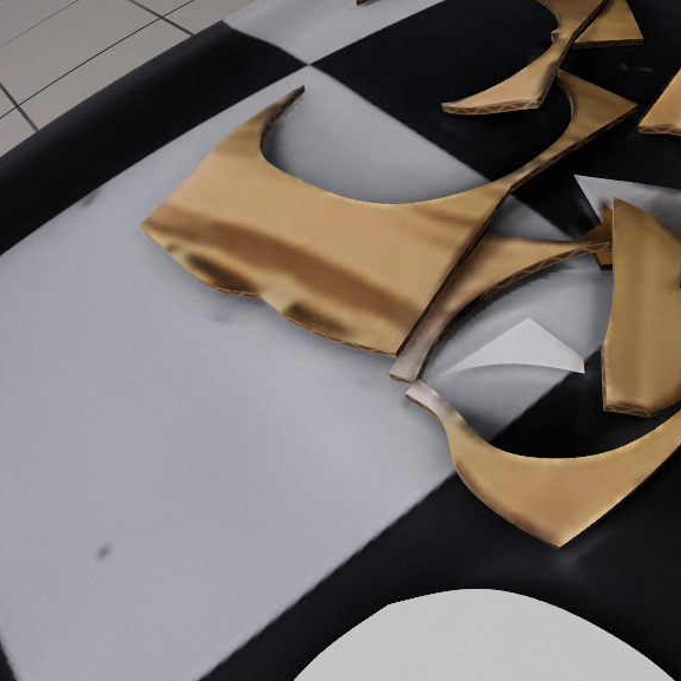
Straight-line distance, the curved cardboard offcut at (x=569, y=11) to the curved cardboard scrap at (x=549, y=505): 15.7cm.
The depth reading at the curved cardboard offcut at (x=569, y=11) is 19.8cm.
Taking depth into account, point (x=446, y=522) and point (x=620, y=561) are 3.0cm apart.
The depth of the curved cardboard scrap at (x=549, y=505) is 11.2cm.
